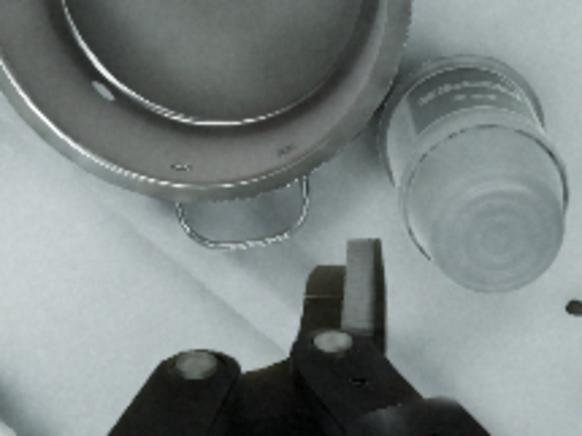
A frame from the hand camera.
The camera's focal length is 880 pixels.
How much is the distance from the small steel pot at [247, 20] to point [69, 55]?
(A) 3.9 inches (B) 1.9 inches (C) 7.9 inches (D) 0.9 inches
(B)
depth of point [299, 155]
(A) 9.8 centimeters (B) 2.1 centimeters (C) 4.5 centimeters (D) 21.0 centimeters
(D)
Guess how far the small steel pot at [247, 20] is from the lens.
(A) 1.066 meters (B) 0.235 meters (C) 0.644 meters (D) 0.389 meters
(B)
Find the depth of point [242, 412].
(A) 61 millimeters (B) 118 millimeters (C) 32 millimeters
(B)
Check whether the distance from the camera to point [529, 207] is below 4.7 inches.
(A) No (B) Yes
(A)
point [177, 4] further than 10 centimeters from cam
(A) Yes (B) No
(A)
